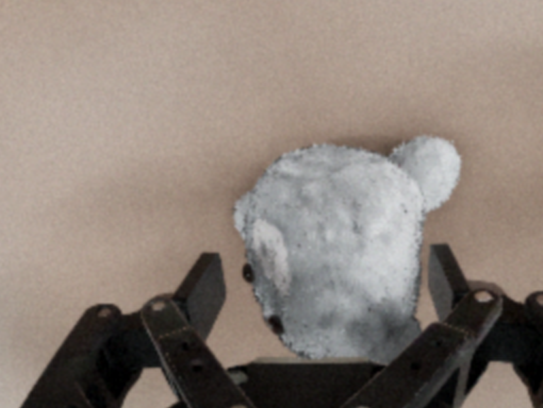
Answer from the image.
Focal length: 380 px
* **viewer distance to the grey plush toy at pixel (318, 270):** 4.8 inches.
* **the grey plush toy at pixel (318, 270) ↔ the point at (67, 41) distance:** 7.6 inches.
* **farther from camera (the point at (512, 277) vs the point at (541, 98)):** The point at (512, 277).
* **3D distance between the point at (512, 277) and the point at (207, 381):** 7.6 inches.
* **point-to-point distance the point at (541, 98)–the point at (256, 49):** 5.8 inches.
